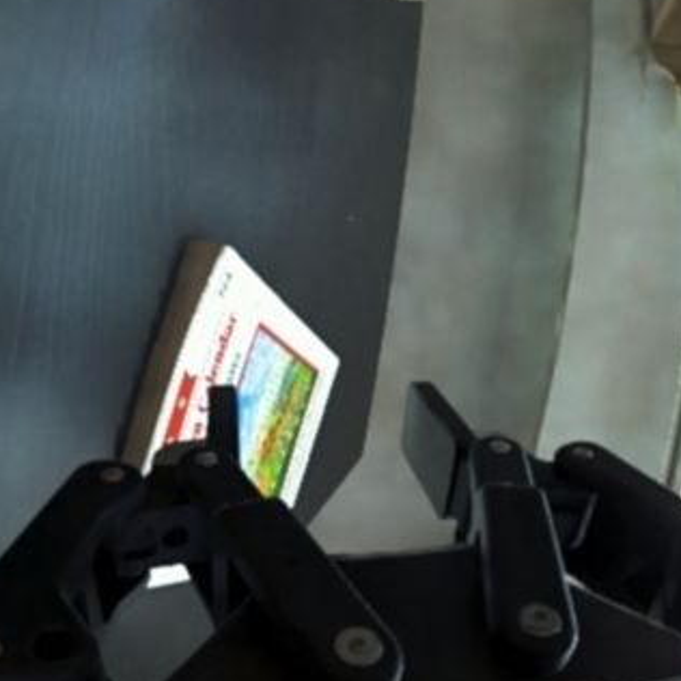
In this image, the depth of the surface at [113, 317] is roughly 187 millimetres.
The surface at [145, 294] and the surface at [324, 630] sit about 152 millimetres from each other.
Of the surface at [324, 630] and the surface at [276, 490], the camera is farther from the surface at [276, 490].
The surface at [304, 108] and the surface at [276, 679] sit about 275 millimetres from each other.
